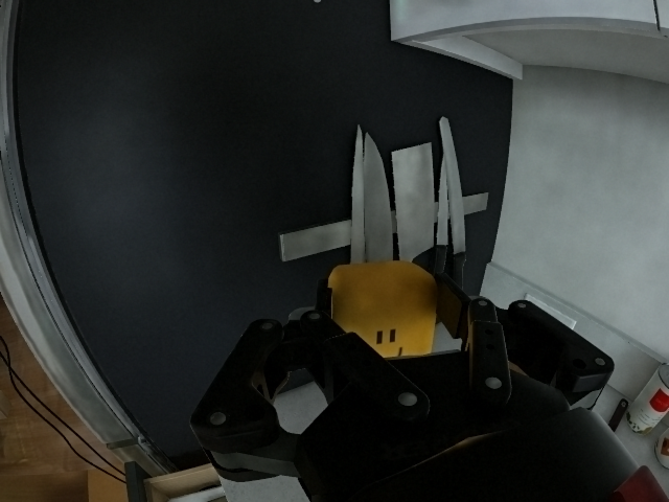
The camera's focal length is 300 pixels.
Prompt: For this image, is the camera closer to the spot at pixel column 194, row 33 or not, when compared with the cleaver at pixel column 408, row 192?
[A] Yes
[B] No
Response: [A]

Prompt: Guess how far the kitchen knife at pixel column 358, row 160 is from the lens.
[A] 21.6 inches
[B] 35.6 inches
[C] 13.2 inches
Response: [C]

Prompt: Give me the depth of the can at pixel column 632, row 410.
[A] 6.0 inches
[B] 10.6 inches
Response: [B]

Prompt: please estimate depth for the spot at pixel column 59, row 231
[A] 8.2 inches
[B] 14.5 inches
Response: [A]

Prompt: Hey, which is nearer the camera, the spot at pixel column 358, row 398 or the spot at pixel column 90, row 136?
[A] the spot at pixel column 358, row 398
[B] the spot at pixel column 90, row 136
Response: [A]

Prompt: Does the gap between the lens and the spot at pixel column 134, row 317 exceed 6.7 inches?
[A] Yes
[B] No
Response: [A]

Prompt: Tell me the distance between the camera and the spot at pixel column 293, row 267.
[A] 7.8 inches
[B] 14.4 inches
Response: [B]

